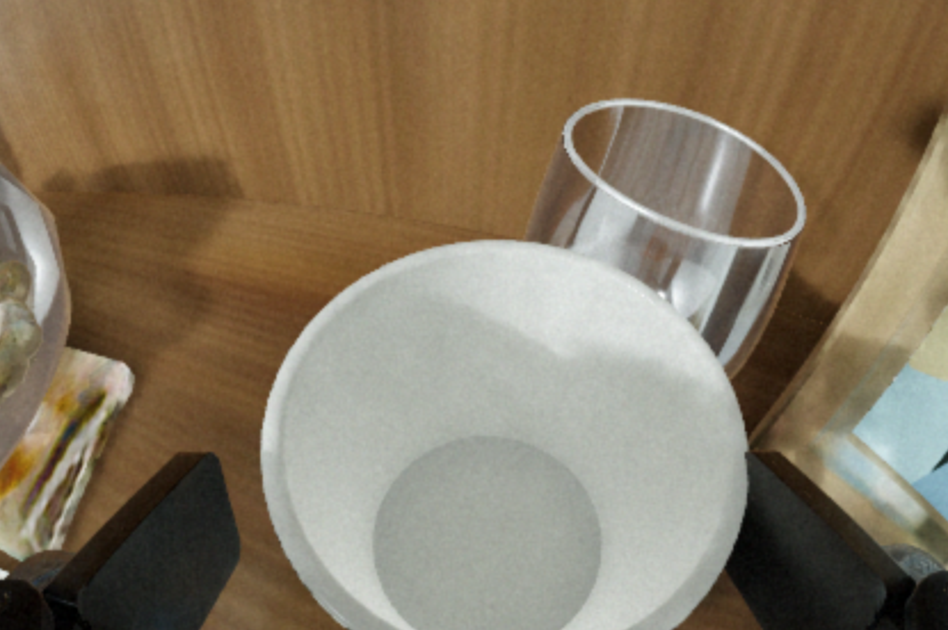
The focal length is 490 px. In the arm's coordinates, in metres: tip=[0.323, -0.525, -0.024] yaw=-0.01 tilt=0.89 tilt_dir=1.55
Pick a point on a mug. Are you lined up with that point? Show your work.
Mug: pixel (542, 491)
Where the gripper would land if lowered vertically: (472, 552)
Gap right in the image ≈ 0.023 m
Gap up in the image ≈ 0.019 m
Image right, in the arm's axes = (cos(yaw), sin(yaw)) = (cos(-0.01), sin(-0.01)) = (1.000, -0.010)
Image up, in the arm's axes = (-sin(yaw), cos(yaw)) = (0.010, 1.000)
Move = gap right · image right + gap up · image up = 0.023 · (1.000, -0.010) + 0.019 · (0.010, 1.000) = (0.023, 0.019) m
New position = tip + move = (0.323, -0.525) + (0.023, 0.019) = (0.346, -0.506) m
Distance to move = √(0.023² + 0.019²) = 0.030 m
Lined up (within 0.02 m)? 0.030 ≥ 0.02, so no
